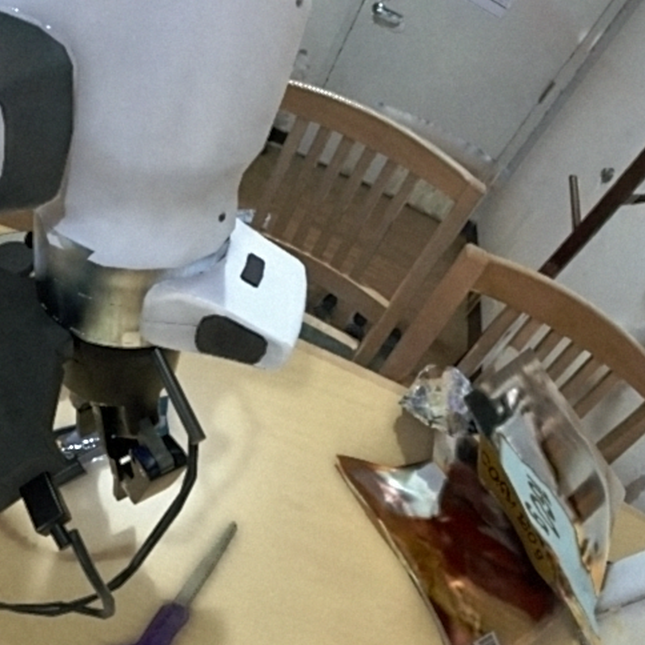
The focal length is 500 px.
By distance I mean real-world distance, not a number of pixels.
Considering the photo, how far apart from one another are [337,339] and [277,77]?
3.039ft

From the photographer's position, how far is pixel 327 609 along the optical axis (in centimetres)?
36.4

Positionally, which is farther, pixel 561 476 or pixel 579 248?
pixel 579 248

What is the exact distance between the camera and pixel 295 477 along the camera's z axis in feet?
1.445

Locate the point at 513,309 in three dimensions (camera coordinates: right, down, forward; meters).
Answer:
(0.284, -0.030, 0.723)

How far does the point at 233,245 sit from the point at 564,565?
396 mm

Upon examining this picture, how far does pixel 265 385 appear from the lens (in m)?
0.501

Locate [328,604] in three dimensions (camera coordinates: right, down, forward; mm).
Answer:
(6, 230, 367)

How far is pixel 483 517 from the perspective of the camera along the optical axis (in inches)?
17.30

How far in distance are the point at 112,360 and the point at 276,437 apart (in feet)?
0.874

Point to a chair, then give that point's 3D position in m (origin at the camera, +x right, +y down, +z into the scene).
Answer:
(564,320), at (0.370, -0.021, 0.721)

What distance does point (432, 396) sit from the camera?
0.496m

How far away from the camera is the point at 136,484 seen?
0.269 m

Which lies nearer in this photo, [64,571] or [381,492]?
[64,571]

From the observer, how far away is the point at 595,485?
1.442 feet

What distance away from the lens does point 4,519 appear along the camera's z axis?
1.037ft

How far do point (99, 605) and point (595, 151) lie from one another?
1.990 meters

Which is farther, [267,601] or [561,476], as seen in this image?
[561,476]
